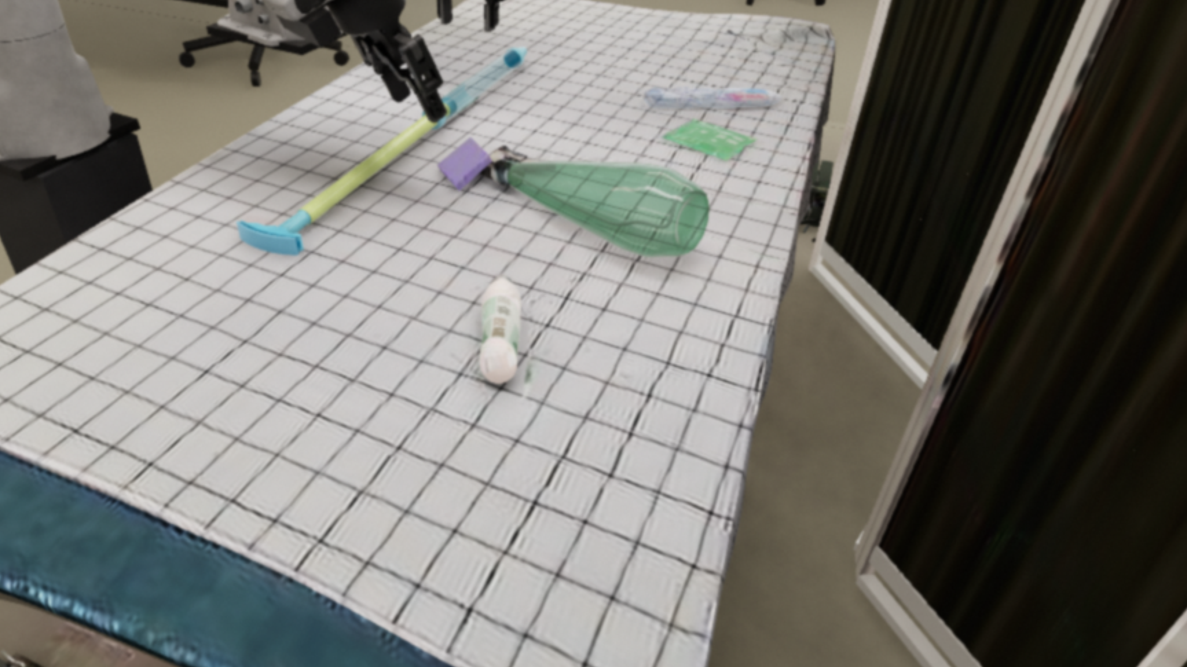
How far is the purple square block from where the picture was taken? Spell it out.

nine hundred fifty-eight millimetres

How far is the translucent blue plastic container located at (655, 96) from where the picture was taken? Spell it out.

one thousand one hundred seventy millimetres

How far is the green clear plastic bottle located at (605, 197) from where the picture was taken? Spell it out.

eight hundred twelve millimetres

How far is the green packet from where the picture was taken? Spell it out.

one thousand sixty-seven millimetres

